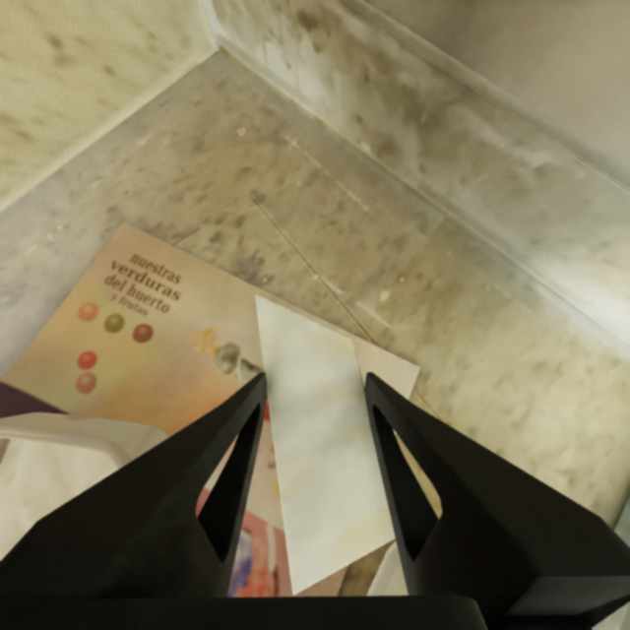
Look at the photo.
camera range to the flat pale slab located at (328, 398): 10.8 centimetres.
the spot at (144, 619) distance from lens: 2.5 centimetres.
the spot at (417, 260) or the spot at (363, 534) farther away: The spot at (417, 260).
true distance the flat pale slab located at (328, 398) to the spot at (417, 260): 15.4 centimetres.
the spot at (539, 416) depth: 16.9 centimetres.
